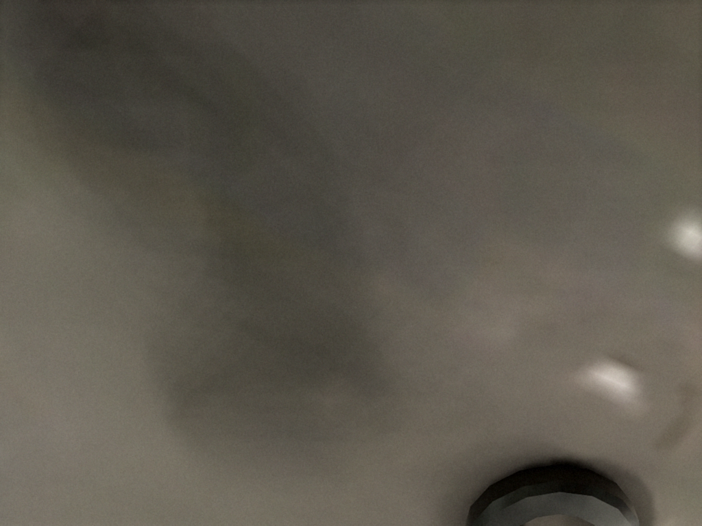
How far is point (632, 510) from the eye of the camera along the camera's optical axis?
0.108 m

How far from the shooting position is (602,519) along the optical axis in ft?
0.352

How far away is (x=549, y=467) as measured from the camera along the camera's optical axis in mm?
108

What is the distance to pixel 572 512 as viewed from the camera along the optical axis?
0.350 feet

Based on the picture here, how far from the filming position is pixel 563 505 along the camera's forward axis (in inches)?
4.18

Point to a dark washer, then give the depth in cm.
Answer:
(558, 495), 10.5 cm

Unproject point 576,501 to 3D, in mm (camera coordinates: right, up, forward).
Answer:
(29, -31, 106)

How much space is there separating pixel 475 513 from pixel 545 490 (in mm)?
11

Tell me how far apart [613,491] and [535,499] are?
0.011 m

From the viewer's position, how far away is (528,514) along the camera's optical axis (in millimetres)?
107

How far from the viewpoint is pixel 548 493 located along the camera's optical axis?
105 millimetres

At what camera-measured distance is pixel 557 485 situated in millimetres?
105

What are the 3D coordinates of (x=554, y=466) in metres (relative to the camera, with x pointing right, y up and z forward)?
(0.027, -0.027, 0.108)
